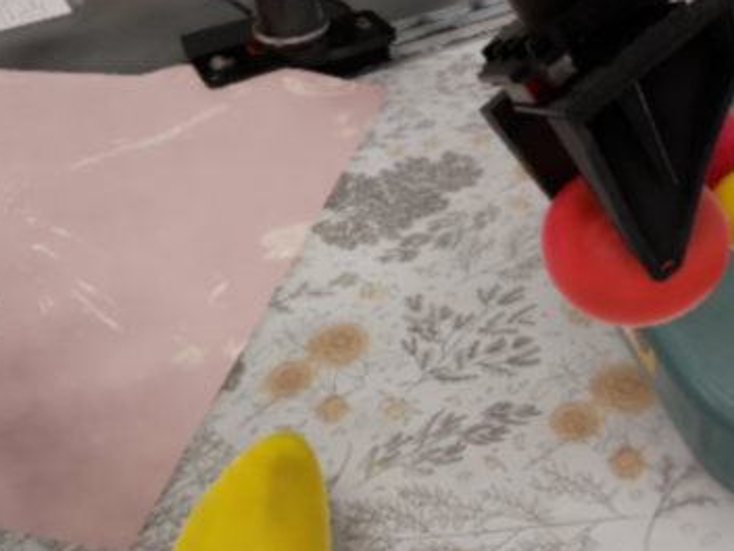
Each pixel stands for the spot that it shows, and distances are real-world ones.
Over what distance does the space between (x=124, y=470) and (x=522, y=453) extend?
22.5cm

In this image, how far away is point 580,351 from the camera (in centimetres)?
46.9

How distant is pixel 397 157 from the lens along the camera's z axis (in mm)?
666

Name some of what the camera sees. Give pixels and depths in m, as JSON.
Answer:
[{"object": "red fruit", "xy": [572, 251], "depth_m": 0.300}]

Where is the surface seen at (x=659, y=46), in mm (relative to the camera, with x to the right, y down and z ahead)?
(92, -71, 242)

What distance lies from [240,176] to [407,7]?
14.63 inches

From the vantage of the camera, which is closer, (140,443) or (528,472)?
(528,472)

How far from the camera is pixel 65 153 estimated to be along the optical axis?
0.729m

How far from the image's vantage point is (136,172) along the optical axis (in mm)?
690

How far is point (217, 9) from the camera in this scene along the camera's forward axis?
3.189ft

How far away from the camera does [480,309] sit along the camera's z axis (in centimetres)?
50.9

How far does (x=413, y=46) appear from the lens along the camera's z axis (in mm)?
845

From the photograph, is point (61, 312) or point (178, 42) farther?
point (178, 42)

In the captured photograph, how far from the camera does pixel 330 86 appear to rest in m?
0.763

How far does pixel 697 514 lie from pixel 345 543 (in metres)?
0.182

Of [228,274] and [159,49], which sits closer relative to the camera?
[228,274]

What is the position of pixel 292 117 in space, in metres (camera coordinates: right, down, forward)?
(-0.066, -0.142, 0.734)

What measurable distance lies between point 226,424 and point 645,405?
0.247 meters
